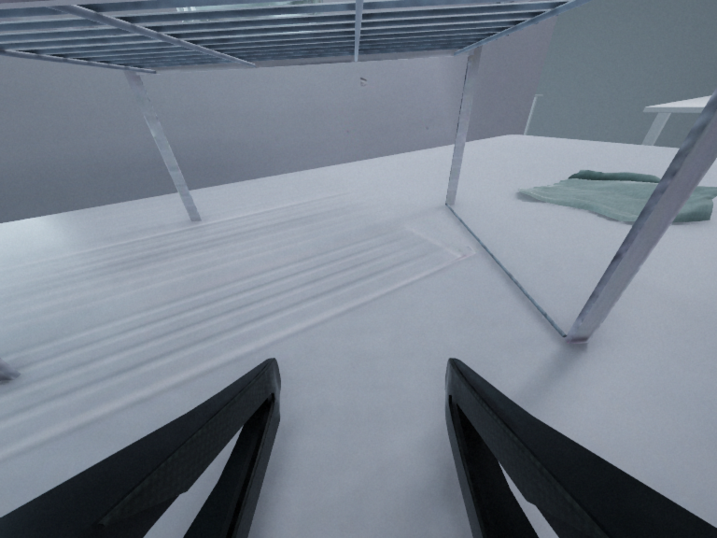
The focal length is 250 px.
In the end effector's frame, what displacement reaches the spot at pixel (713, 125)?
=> Right 11.6 cm, up 8.4 cm and forward 2.7 cm.
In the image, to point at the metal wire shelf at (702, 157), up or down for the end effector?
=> Up.
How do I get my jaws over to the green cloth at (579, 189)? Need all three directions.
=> Right 28.5 cm, up 4.0 cm and forward 28.7 cm.
